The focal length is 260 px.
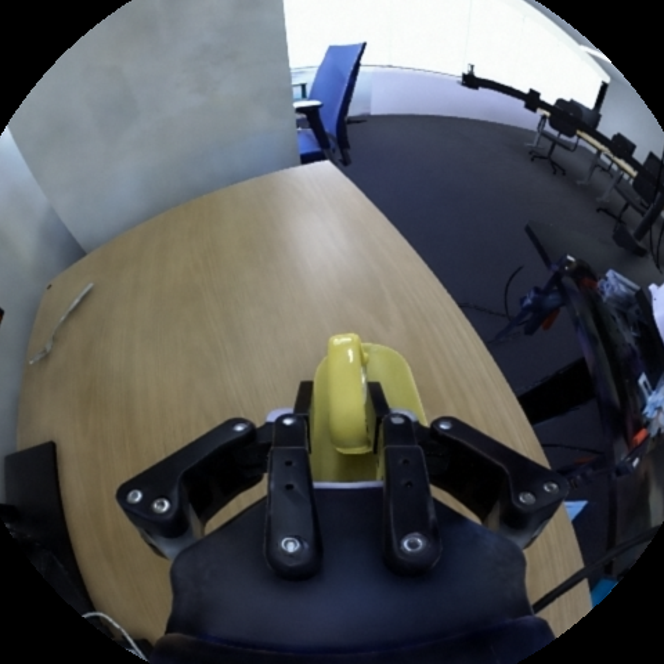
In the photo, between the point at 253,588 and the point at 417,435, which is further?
the point at 417,435

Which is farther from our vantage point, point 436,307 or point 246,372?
point 436,307

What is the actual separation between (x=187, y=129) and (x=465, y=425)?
74.3 cm

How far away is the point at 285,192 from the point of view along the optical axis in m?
0.414

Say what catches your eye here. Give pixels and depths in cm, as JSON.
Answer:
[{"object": "office chair", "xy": [334, 96], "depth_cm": 97.6}]

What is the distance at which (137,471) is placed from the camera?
20.0cm

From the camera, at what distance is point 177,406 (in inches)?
9.36

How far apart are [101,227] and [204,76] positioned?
0.490 metres

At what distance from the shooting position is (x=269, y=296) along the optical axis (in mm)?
301

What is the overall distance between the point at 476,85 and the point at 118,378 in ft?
2.658

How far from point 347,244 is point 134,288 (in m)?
0.329

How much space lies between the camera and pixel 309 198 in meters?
0.401

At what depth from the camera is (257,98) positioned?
44.5 cm

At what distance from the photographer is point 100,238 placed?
52.9 cm

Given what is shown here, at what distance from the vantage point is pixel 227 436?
84mm

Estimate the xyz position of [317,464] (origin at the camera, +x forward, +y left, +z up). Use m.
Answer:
(0.134, 0.008, -0.073)

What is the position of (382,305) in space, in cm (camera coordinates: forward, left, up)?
(28.9, -5.6, 3.0)

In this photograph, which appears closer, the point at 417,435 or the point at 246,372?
the point at 417,435
